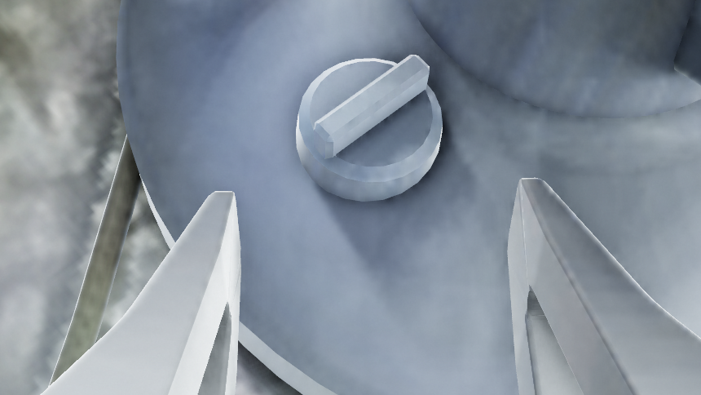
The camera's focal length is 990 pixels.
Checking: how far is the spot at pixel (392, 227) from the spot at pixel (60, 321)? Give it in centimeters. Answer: Approx. 7.2 cm.
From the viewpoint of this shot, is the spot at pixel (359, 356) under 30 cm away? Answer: Yes.
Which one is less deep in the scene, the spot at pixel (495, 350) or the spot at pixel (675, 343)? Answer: The spot at pixel (675, 343).
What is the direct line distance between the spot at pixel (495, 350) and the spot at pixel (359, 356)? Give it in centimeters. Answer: Approx. 2.3 cm.
